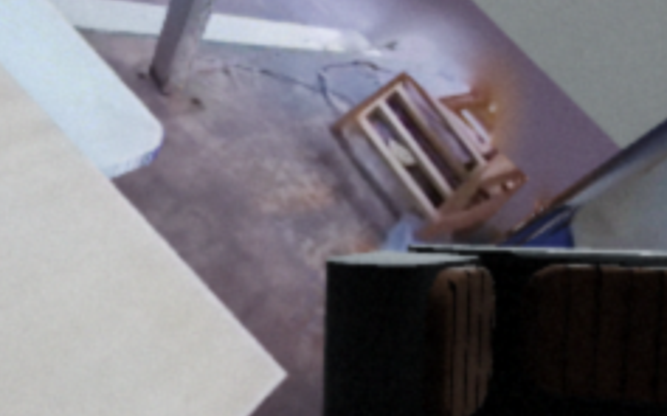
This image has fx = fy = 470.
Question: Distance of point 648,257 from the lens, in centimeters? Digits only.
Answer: 6

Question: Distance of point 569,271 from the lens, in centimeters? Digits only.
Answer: 6

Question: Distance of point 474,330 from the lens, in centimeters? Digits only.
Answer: 5

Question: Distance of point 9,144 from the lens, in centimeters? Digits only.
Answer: 39

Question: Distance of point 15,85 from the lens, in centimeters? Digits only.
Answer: 43

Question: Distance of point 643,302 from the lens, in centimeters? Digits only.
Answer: 6

